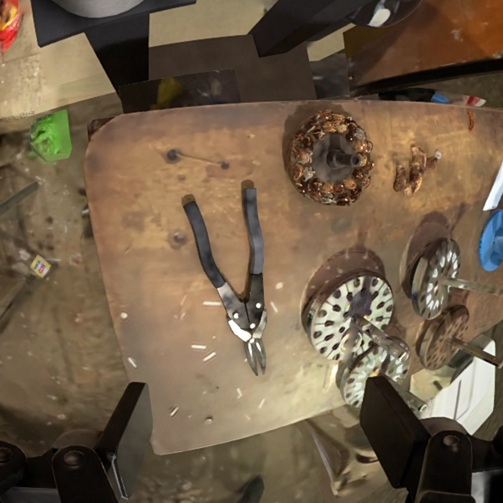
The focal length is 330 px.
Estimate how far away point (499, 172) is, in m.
0.546
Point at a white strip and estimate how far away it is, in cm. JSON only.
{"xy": [495, 190], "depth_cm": 54.9}
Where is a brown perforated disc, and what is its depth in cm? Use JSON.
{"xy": [451, 326], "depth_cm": 53.2}
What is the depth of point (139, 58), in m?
0.717
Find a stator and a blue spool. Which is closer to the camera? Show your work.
Stator: at (332, 141), depth: about 40.2 cm
Blue spool: at (493, 236), depth: about 54.8 cm
Depths: 40.2 < 54.8
Answer: stator
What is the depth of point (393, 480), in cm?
6.5
